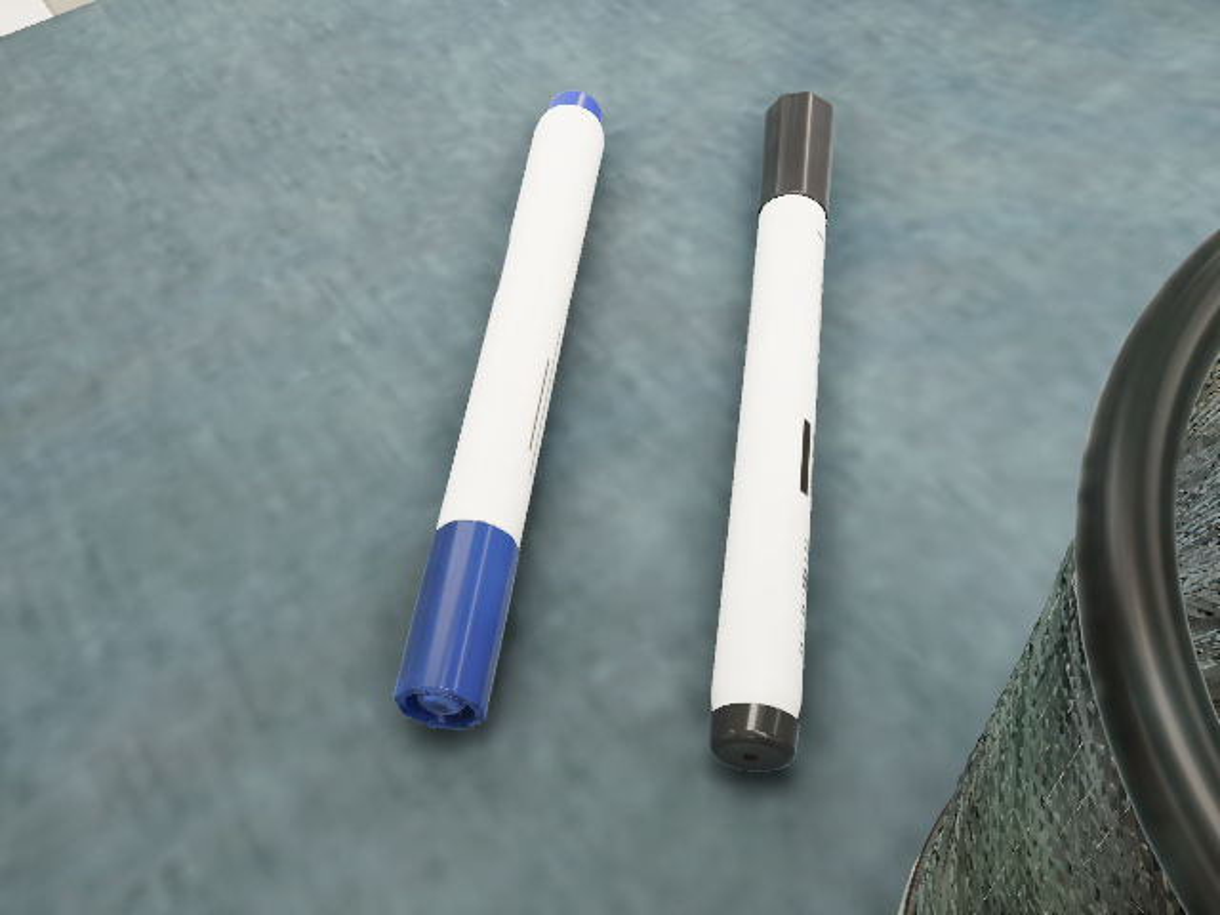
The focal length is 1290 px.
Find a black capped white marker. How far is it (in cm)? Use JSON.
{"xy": [767, 418], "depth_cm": 22.9}
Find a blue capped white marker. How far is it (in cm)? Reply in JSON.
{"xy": [551, 243], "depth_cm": 25.7}
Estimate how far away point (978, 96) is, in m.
0.300
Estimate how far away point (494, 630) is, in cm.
21.0
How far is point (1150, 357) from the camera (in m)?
0.084
